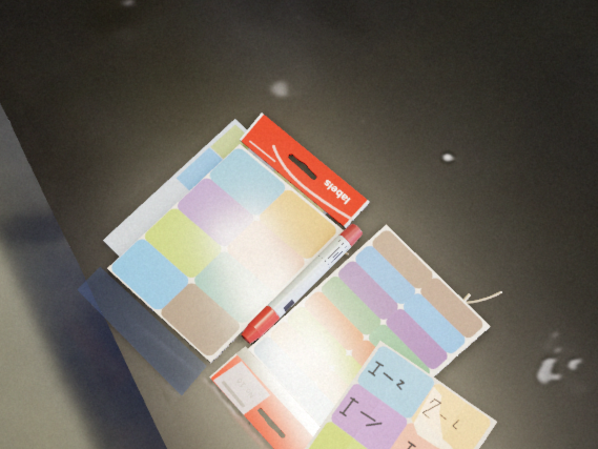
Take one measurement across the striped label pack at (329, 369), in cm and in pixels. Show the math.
Physical span ≈ 21.9 cm
Opposite edges: (258, 431), (439, 275)
Apparent span = √((439 − 258)² + (431 − 275)²) = 239 px
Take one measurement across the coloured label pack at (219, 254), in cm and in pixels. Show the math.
Physical span ≈ 17.5 cm
Opposite edges: (158, 316), (289, 185)
Apparent span = √((289 − 158)² + (316 − 185)²) = 185 px
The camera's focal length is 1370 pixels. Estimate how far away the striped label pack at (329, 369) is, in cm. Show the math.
Distance from the camera = focal length × physical span ÷ apparent span = 1370 × 21.9 ÷ 239 = 125.5 cm
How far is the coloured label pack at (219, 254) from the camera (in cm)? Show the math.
Distance from the camera = focal length × physical span ÷ apparent span = 1370 × 17.5 ÷ 185 = 129.6 cm
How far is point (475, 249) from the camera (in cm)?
127.0
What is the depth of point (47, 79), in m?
1.345
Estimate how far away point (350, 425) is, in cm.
121.3
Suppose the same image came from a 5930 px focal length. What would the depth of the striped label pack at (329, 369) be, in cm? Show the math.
Distance from the camera = focal length × physical span ÷ apparent span = 5930 × 21.9 ÷ 239 = 543.4 cm
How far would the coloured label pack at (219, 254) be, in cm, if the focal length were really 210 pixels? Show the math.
Distance from the camera = focal length × physical span ÷ apparent span = 210 × 17.5 ÷ 185 = 19.9 cm
